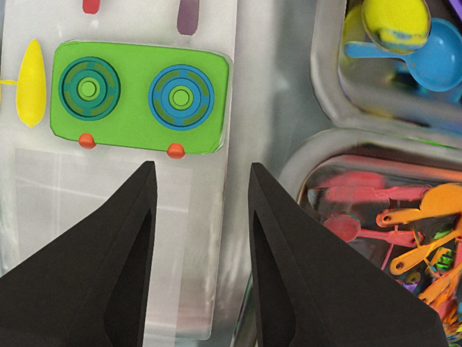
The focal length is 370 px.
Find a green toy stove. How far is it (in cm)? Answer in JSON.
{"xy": [194, 110], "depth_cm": 16.9}
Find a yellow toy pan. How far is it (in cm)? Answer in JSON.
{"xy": [383, 14], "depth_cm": 16.9}
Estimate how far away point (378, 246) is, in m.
0.209
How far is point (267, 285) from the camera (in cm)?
9.6
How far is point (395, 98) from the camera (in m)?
0.175
